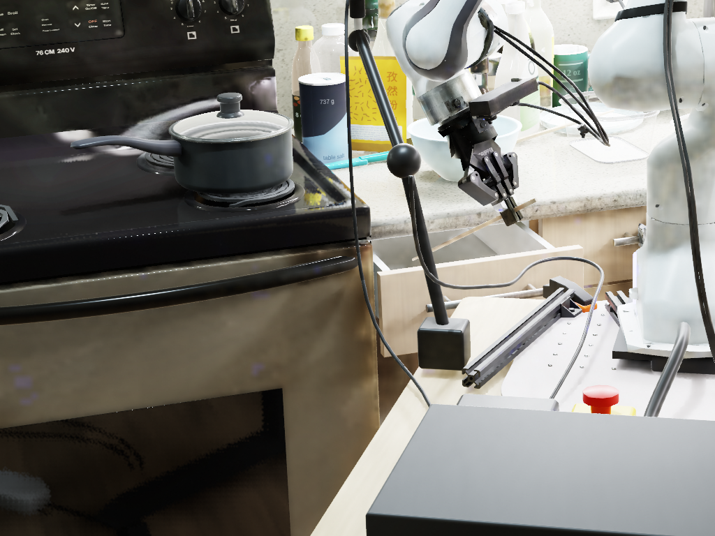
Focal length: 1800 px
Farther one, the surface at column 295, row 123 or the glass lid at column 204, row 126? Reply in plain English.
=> I think the surface at column 295, row 123.
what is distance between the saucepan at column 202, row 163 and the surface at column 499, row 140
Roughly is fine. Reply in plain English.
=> Estimated: 0.5 m.
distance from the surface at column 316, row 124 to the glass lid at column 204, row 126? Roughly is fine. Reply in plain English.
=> Looks like 0.4 m.
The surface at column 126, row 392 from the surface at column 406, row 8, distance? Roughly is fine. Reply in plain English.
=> ~0.7 m
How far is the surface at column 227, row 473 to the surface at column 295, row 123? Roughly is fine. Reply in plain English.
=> It comes to 0.8 m.
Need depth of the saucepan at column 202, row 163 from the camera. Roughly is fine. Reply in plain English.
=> Its depth is about 2.7 m.
